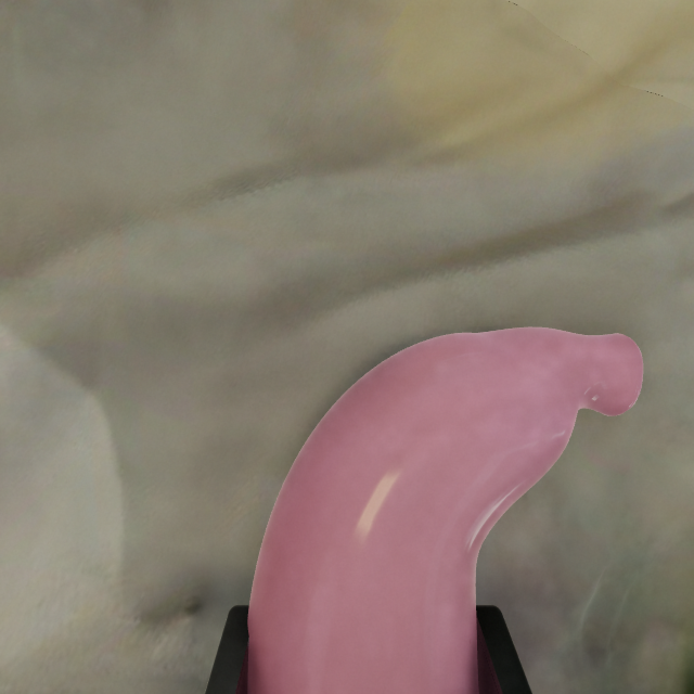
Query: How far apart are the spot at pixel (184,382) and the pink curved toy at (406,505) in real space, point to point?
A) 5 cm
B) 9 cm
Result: B
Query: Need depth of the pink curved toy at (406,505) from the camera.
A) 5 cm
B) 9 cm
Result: B
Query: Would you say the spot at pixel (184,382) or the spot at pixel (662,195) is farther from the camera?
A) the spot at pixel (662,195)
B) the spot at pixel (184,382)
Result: A
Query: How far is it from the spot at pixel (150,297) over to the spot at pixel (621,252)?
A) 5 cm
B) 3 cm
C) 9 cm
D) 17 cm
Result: D
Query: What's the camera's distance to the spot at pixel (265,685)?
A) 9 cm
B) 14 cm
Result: A
